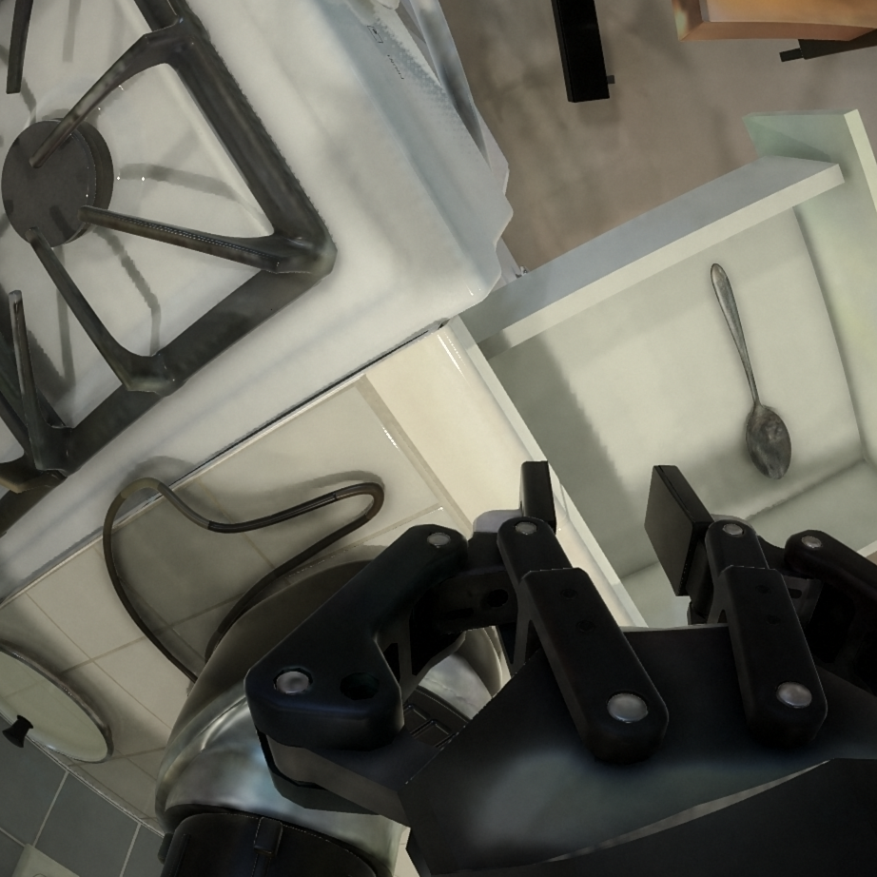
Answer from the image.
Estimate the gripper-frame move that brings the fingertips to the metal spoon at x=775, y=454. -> You'd move 20.9 centimetres right, 11.2 centimetres down and 28.4 centimetres forward.
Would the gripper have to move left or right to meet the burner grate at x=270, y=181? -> Left.
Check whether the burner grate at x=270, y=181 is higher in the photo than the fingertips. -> Yes.
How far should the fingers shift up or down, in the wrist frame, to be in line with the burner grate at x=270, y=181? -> Nudge it 9.7 centimetres up.
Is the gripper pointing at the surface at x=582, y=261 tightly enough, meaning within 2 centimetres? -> No.
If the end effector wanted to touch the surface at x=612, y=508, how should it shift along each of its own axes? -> The fingertips will meet the surface at x=612, y=508 after a gripper-frame move of 7.0 centimetres right, 16.8 centimetres down and 30.1 centimetres forward.
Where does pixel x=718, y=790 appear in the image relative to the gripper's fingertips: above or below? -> Pixel x=718, y=790 appears below the gripper's fingertips in the image.
